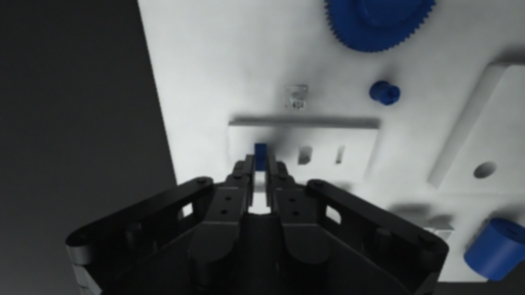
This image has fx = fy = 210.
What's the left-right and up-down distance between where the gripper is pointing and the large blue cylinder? Move 23.3 centimetres right and 10.6 centimetres down.
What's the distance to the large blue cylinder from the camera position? Roughly 21.2 centimetres.
